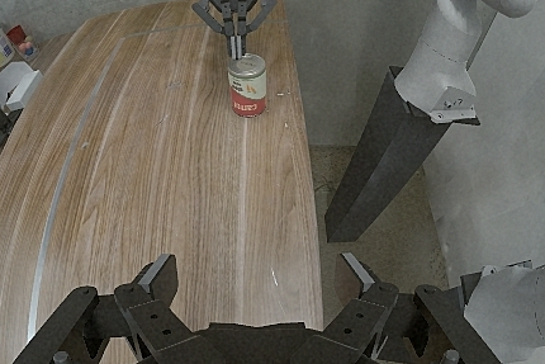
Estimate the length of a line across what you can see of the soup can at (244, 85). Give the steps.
Actual size: about 6.3 cm
Edges: (229, 85), (266, 85)
Size in pixels = 266 - 229 = 37 px
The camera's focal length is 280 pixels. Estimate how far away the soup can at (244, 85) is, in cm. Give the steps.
Depth = focal length * actual size / size in pixels = 280 * 6.3 / 37 = 47.7 cm
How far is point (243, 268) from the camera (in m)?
0.392
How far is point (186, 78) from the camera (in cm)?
58.3
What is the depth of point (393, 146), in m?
0.628
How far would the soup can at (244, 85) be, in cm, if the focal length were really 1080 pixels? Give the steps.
Depth = focal length * actual size / size in pixels = 1080 * 6.3 / 37 = 183.9 cm
